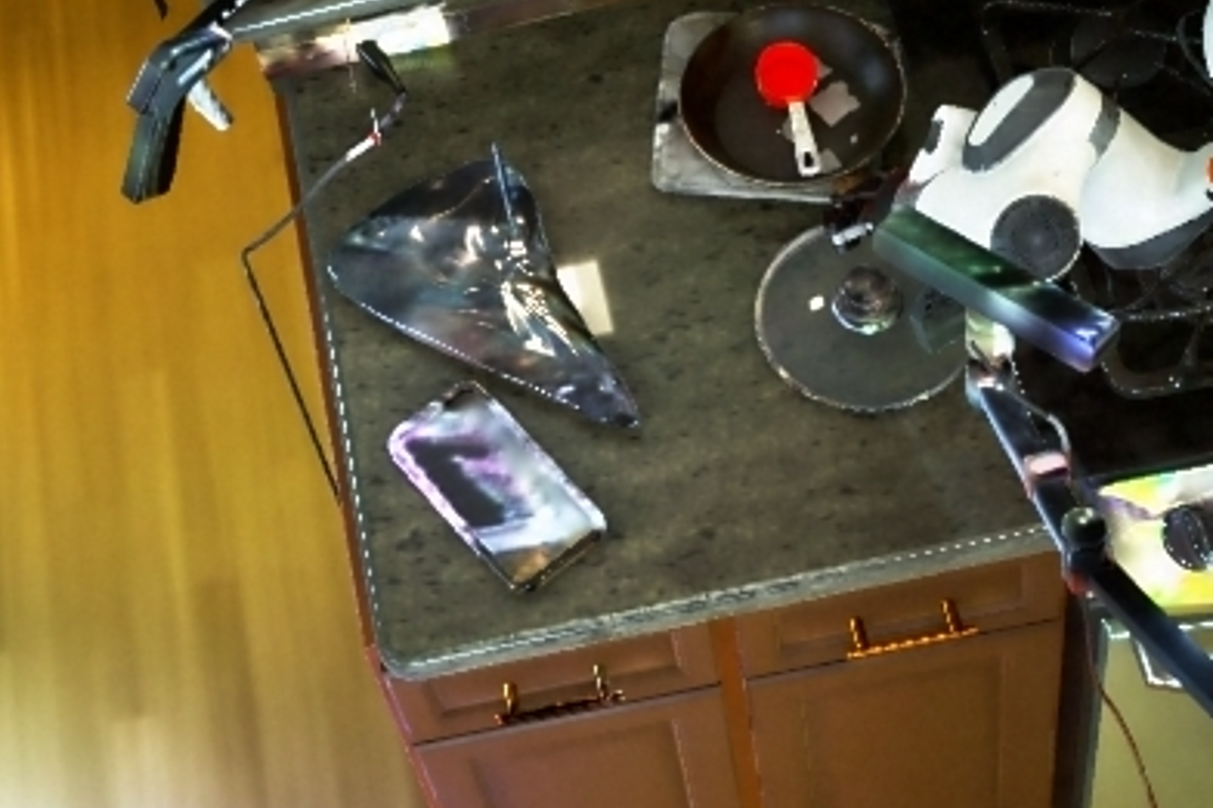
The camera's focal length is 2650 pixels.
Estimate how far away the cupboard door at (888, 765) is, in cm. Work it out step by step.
Physical size ≈ 27.8 cm
Opposite edges: (761, 790), (1051, 735)
Apparent size = √((1051 - 761)² + (790 - 735)²) = 295 px
Distance = focal length × physical size / apparent size = 2650 × 27.8 / 295 = 249.7 cm
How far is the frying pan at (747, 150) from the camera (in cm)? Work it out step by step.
Physical size ≈ 20.0 cm
Opposite edges: (678, 85), (903, 105)
Apparent size = √((903 - 678)² + (105 - 85)²) = 226 px
Distance = focal length × physical size / apparent size = 2650 × 20.0 / 226 = 234.5 cm
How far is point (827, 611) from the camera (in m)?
2.257
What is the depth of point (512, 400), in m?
2.313
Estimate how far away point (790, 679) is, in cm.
234.6
